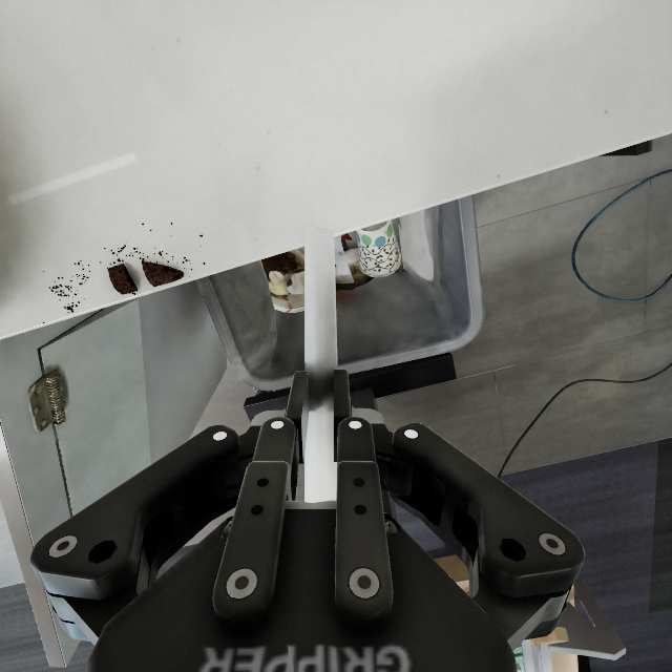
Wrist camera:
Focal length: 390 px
**Estimate how far from the lens the spot at pixel column 452, row 230 is. A rough figure will do.**
around 0.55 m

**I want to know how far the spot at pixel column 16, row 469 is from the camera. A rough figure will do.**
around 0.34 m

**What's the distance to the spot at pixel column 188, row 131 from the camera position? A rough figure will do.**
around 0.19 m

**Is the spot at pixel column 35, row 113 nearer to the point the photo was taken from than the spot at pixel column 412, row 400? Return a boolean.**
true

**Depth estimate for the spot at pixel column 307, row 593, please. A rough figure will do.**
around 0.08 m

**In three-dimensional space, how far apart are the spot at pixel column 16, row 469 and the spot at pixel column 307, row 593? A rough figure will do.**
around 0.38 m

**What's the depth to the spot at pixel column 170, row 447? A rough figure will do.**
around 0.73 m

